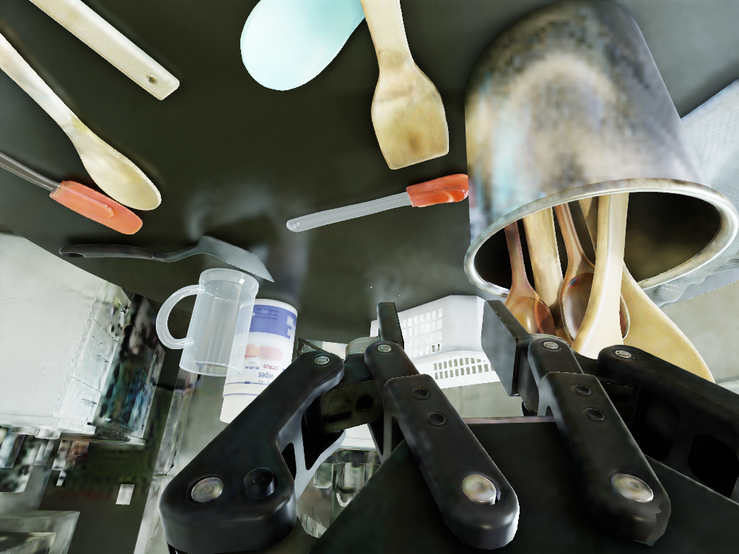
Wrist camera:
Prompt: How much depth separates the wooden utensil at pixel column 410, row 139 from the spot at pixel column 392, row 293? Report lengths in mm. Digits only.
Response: 330

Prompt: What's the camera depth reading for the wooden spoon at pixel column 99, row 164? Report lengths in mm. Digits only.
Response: 418

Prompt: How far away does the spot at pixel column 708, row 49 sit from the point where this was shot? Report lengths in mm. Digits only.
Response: 288

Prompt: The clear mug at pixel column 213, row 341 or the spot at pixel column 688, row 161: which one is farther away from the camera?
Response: clear mug at pixel column 213, row 341

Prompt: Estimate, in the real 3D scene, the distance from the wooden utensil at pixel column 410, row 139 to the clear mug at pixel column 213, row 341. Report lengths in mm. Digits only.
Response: 404

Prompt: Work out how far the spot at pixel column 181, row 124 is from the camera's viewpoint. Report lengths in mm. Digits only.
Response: 372

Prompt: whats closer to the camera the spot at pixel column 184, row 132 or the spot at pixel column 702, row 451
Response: spot at pixel column 702, row 451

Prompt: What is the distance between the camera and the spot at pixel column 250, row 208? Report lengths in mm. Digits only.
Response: 486

